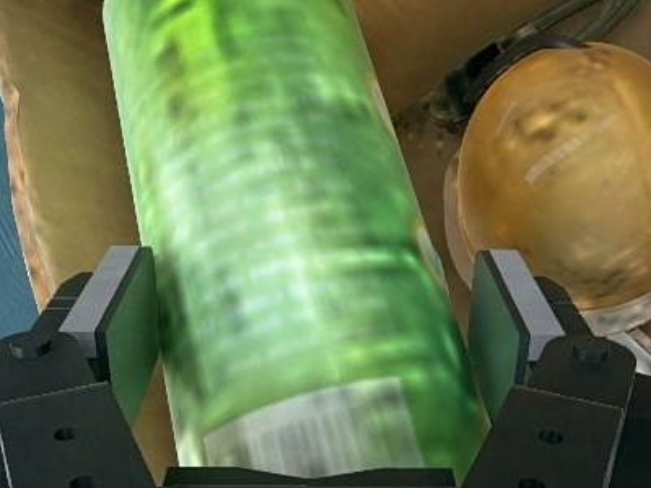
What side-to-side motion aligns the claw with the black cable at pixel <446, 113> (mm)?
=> Right by 43 mm.
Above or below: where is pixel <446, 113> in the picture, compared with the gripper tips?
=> Above.
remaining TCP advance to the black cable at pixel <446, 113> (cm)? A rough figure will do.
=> 15 cm.
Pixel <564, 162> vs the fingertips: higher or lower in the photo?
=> Higher.
